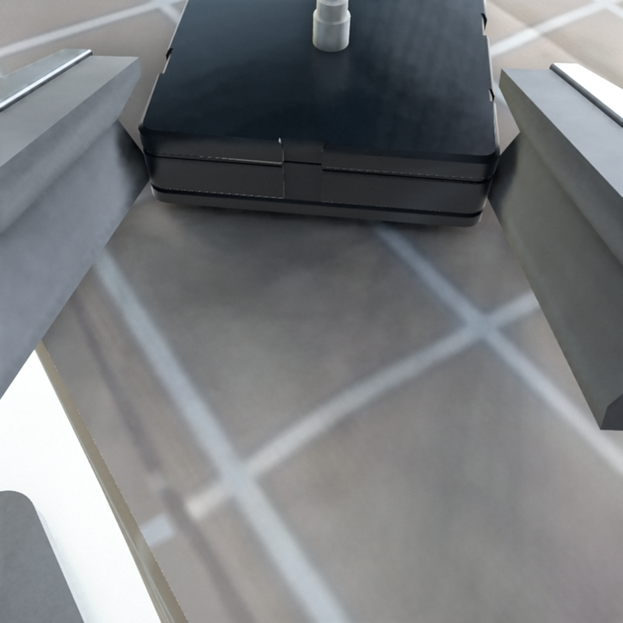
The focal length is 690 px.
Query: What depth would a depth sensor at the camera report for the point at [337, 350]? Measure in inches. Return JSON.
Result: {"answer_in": 4.0}
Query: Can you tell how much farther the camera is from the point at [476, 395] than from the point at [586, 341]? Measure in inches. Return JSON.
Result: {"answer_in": 1.2}
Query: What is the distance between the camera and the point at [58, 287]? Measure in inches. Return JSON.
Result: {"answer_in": 3.1}
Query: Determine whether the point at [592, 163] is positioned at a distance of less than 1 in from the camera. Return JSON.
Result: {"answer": false}
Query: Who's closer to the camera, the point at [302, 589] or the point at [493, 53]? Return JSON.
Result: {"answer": "point at [302, 589]"}
